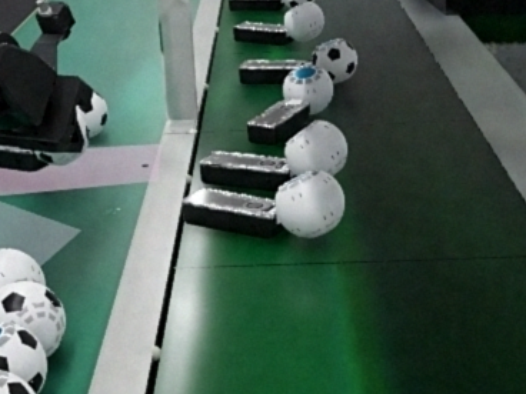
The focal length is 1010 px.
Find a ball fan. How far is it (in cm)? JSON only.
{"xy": [310, 153], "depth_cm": 104.5}
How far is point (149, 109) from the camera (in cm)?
141.9
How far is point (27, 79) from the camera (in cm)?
88.3
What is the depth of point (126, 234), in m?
1.02
